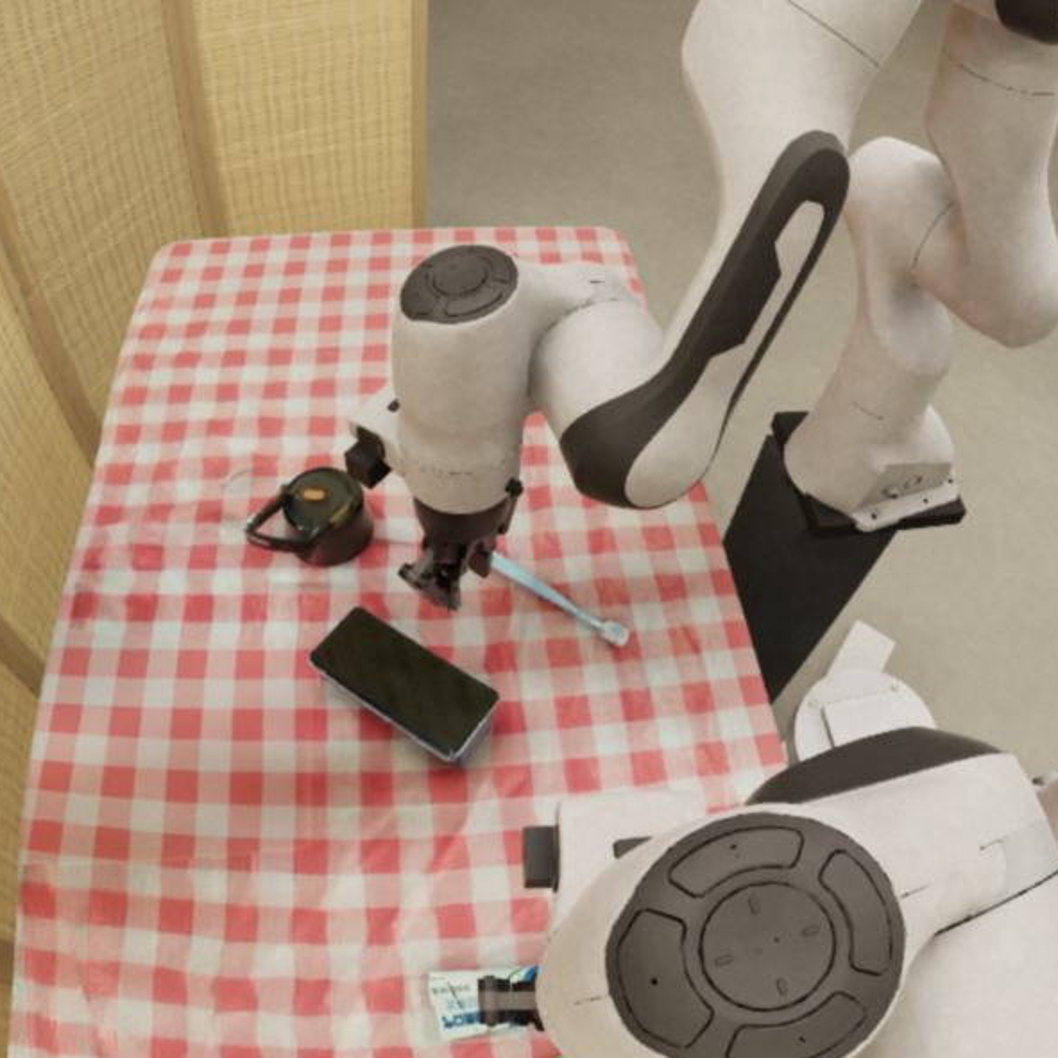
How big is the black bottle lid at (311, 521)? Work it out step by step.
Real size ≈ 9.9 cm
Endpoints: (299, 560), (328, 467)
Size in the image = sqrt((328 - 299)^2 + (560 - 467)^2) = 97 px
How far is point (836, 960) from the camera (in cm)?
15.6
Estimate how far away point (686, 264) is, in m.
2.429
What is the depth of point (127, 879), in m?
0.550
